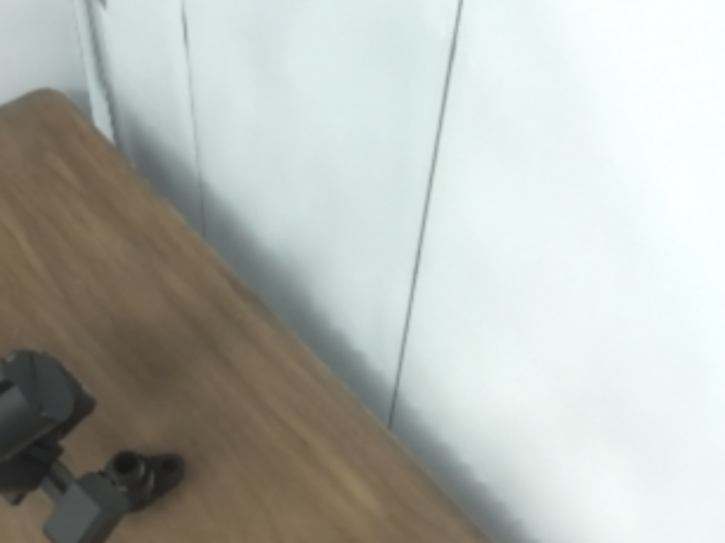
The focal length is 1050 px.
(1) Pixel (605, 140) from the black holder at pixel (133, 470), distance in inches?
Solution: I get 21.3 in.
(2) What's the distance to pixel (98, 312) from the camera position in inches?
Solution: About 43.3 in from the camera.
(3) Now determine: the black holder at pixel (133, 470) or pixel (492, 241), which is farther from the camera?
Solution: My answer is the black holder at pixel (133, 470).
